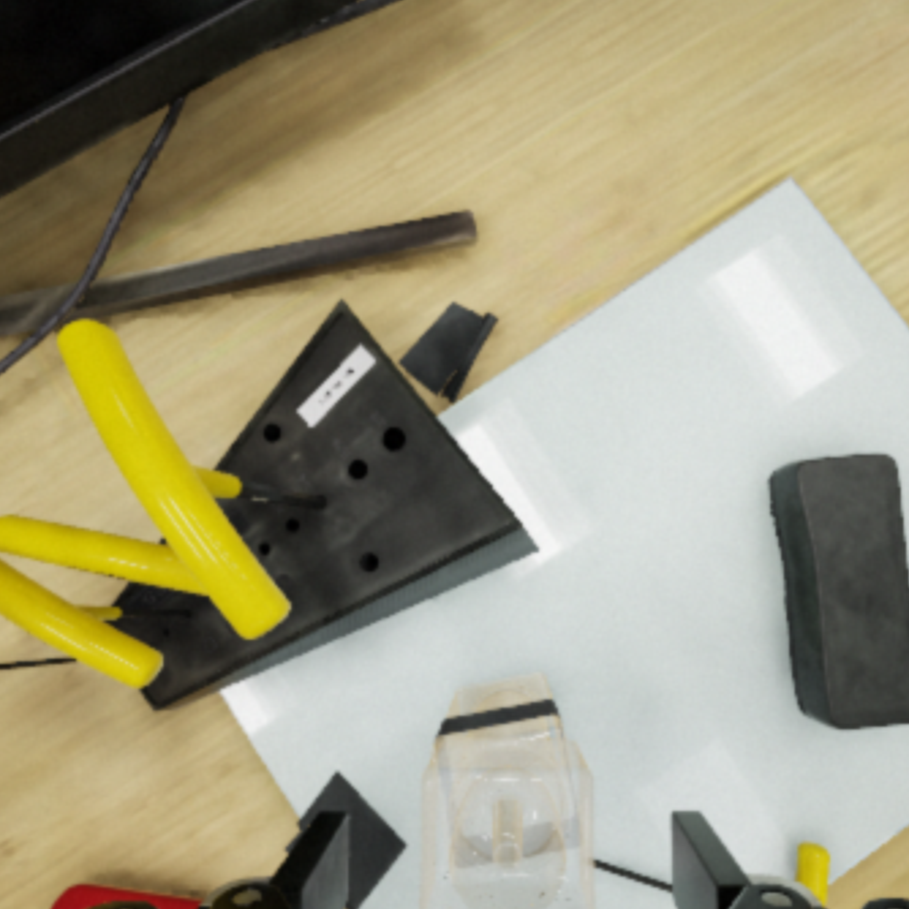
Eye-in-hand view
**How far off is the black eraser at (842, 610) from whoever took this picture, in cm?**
29.2

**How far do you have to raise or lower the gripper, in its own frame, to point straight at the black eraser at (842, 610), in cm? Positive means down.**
-4.8

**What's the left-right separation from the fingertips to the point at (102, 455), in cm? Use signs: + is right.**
-21.3

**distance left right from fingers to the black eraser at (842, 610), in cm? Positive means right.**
15.3

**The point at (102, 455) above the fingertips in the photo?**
yes

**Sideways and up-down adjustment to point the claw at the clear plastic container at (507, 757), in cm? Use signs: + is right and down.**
-0.1, -1.5

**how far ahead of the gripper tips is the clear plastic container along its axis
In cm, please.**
1.8

